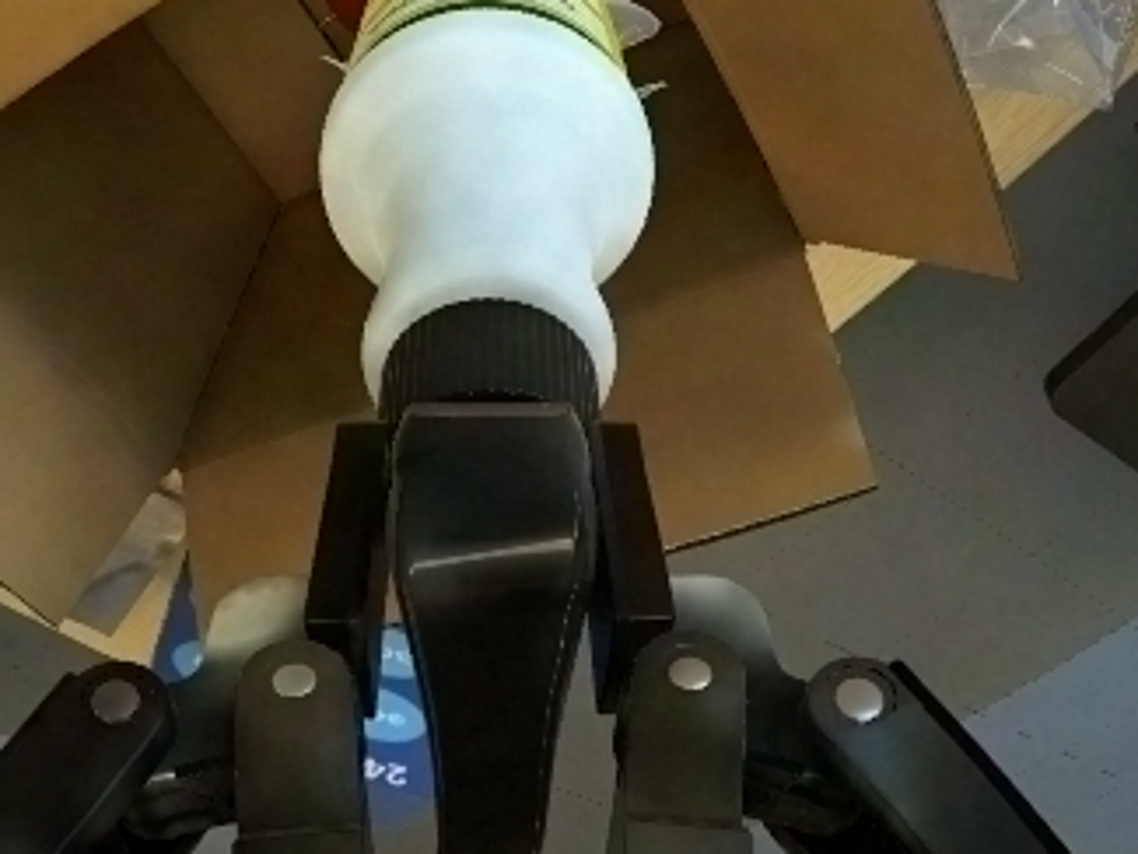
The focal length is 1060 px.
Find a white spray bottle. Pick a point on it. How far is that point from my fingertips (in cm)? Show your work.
Where the fingertips would meet: at (489, 459), depth ≈ 15.1 cm
White spray bottle: at (533, 197), depth ≈ 17.2 cm
Forward = object depth − fingertip depth = 17.2 − 15.1 = 2.1 cm
Right of the fingertips ≈ 0.7 cm
Down from the fingertips ≈ -4.1 cm
Straight-line distance = √(forward² + right² + down²) = √(2.1² + 0.7² + (-4.1)²) = 4.7 cm
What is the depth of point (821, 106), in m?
0.339
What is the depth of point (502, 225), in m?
0.159
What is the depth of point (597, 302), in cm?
15.8
